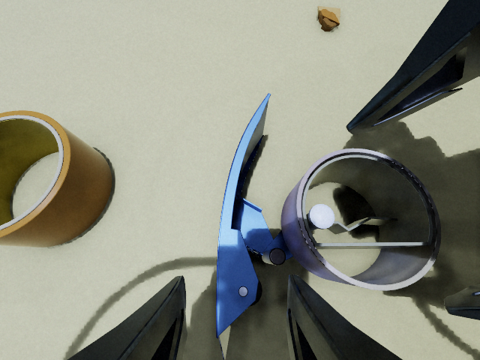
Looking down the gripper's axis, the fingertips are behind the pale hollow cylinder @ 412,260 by 3 cm.
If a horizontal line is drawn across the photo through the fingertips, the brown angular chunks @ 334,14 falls above it.
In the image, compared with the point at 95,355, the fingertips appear higher.
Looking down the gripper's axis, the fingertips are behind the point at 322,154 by 12 cm.
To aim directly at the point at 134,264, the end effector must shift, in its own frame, down.
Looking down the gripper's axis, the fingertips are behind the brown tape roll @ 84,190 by 7 cm.
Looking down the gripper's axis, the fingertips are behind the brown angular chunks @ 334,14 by 21 cm.
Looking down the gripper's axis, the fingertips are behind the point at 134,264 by 6 cm.
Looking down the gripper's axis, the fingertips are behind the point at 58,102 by 16 cm.
